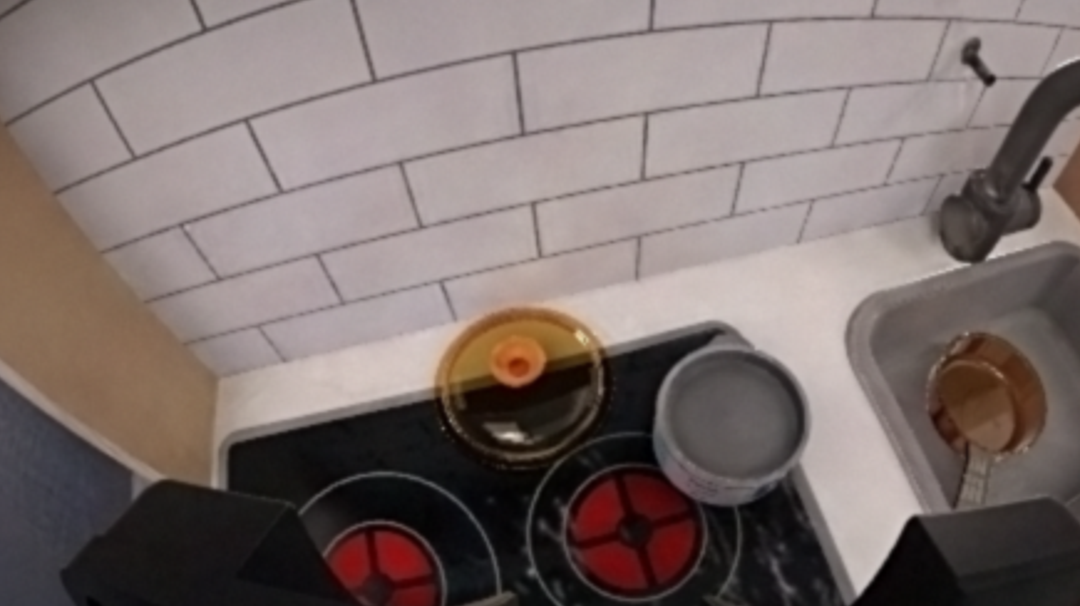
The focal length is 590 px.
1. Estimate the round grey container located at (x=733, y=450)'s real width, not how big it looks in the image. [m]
Roughly 0.07 m.
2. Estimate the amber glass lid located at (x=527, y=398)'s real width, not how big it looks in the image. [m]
Roughly 0.08 m.
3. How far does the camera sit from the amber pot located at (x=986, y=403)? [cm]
About 34 cm from the camera.
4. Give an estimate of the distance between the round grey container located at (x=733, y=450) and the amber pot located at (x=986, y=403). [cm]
22 cm or so.
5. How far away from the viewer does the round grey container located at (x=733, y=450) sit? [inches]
Maybe 9 in.
